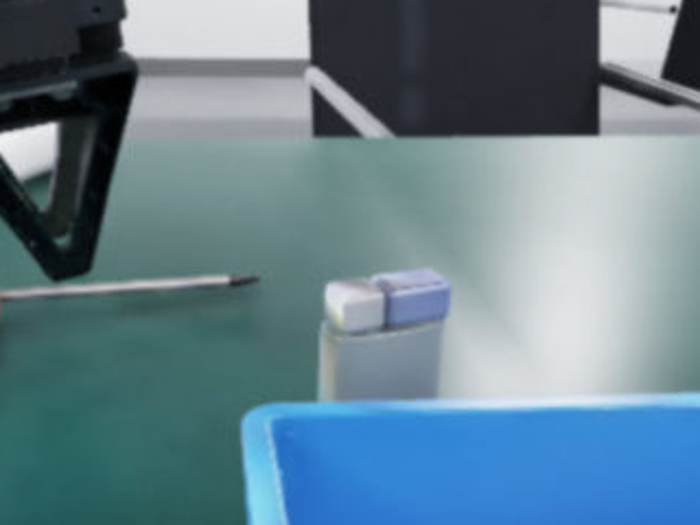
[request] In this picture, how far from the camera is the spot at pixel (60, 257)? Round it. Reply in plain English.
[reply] Around 13 in.
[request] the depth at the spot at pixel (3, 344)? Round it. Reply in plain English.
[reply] Close to 14 in.
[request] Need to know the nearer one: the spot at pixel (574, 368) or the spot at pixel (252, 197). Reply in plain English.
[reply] The spot at pixel (574, 368) is in front.
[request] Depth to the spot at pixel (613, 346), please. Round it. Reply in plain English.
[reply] Depth: 14 in.
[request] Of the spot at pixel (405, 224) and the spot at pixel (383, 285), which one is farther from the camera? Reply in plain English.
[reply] The spot at pixel (405, 224) is the more distant one.
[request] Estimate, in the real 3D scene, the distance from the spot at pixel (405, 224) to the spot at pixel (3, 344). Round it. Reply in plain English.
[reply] Around 9 in, point to point.
